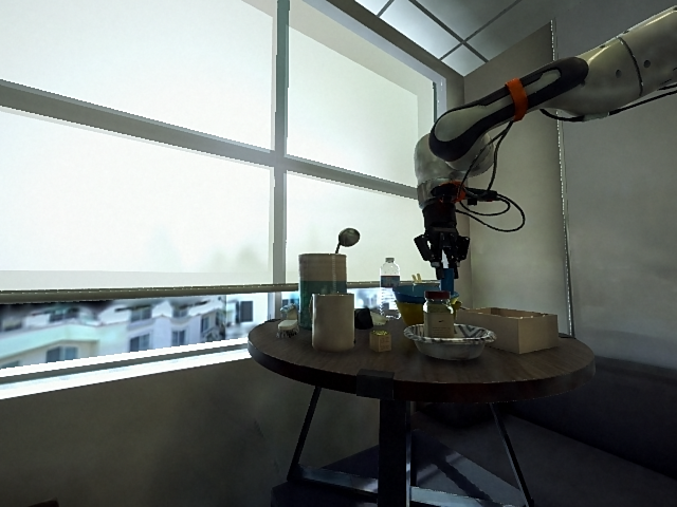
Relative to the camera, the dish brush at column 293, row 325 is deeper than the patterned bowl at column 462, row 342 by 0.21 m.
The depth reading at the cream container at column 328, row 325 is 0.48 m.
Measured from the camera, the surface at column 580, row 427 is 1.31 m away.
